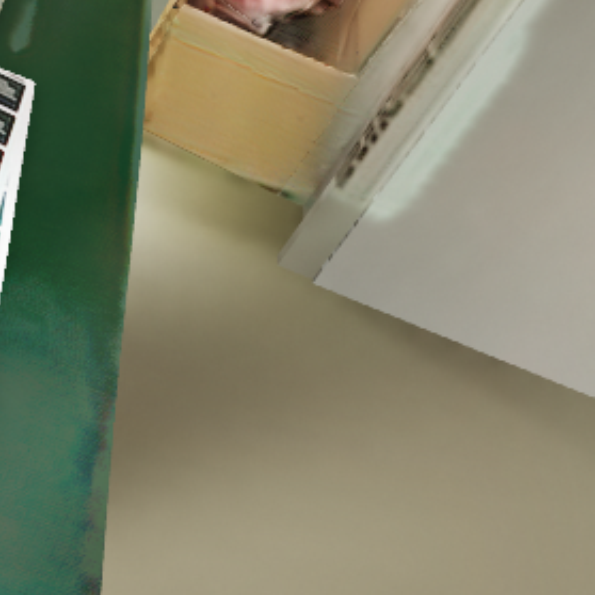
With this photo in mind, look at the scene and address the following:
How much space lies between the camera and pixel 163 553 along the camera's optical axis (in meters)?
1.671

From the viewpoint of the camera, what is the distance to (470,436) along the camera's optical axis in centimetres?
209.2

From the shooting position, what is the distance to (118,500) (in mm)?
1690

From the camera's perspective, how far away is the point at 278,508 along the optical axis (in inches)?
71.26

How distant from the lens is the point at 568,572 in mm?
2001

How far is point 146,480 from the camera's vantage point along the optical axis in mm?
1732

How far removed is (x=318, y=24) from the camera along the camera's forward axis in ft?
7.481

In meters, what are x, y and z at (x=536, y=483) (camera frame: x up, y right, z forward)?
(-0.244, 0.313, 2.095)

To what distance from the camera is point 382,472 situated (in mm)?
1950

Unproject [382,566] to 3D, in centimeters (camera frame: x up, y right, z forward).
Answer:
(-31.2, 10.0, 183.4)

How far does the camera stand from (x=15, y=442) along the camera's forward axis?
1.943 feet

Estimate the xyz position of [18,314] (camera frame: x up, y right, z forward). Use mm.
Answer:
(-7, -114, 641)
